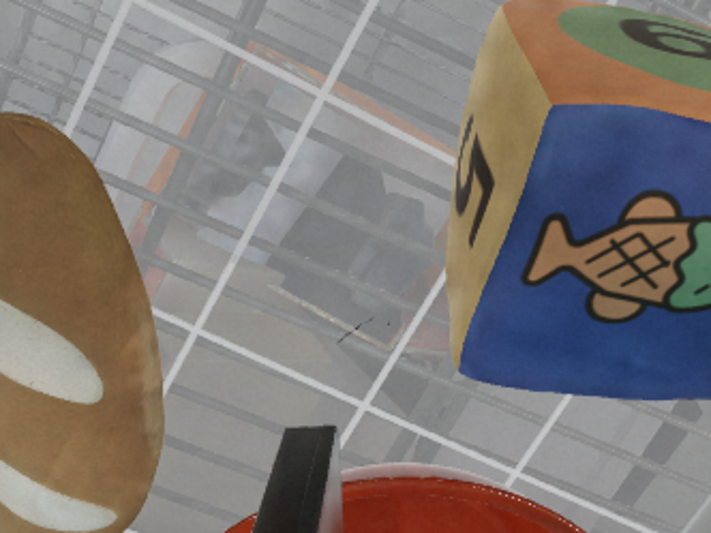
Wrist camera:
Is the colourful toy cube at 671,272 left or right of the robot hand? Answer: right
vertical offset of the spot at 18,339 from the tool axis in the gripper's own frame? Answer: 31 mm down
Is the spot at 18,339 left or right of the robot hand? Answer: left
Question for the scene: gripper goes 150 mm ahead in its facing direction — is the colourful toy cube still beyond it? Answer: no
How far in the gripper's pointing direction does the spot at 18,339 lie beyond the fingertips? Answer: 122 mm
